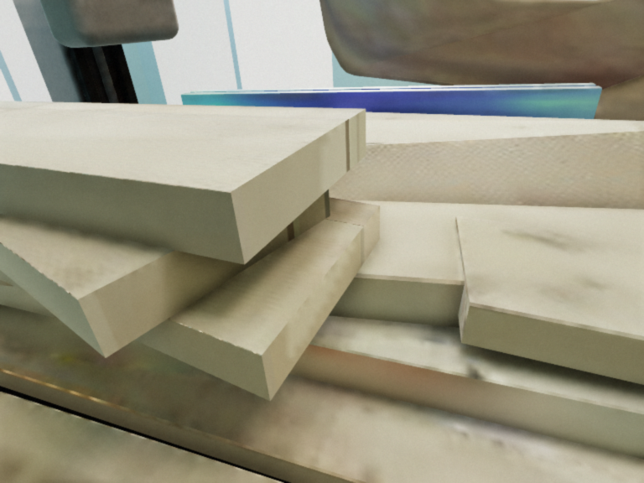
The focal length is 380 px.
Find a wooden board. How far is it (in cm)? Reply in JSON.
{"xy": [260, 327], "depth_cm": 8.8}
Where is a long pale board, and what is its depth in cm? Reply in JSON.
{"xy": [572, 276], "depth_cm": 12.0}
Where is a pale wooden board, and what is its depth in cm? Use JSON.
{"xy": [251, 166], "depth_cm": 8.6}
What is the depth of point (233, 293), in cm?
10.0
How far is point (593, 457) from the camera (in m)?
0.109
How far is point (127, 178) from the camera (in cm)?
8.4
